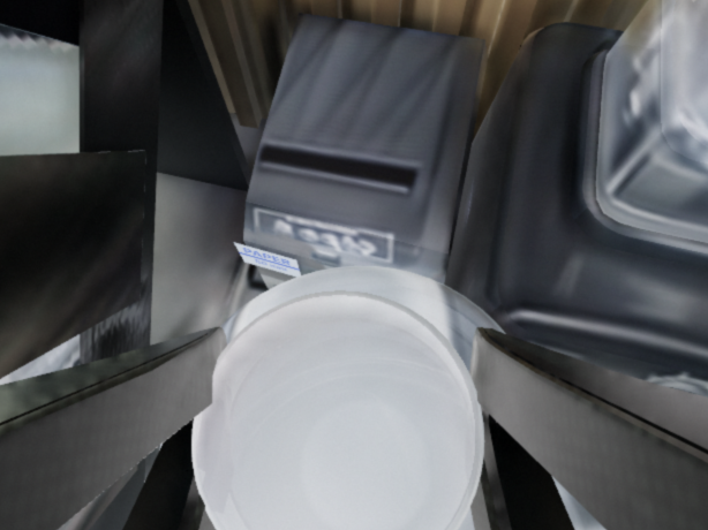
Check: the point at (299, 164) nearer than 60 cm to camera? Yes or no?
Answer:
yes
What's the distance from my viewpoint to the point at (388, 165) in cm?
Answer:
27
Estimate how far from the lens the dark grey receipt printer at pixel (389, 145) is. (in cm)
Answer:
27
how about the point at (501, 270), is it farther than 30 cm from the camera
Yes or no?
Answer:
no
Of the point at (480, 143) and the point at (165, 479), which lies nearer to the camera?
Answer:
point at (165, 479)
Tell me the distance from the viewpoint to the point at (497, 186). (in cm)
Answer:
23
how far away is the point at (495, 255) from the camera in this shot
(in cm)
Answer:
21
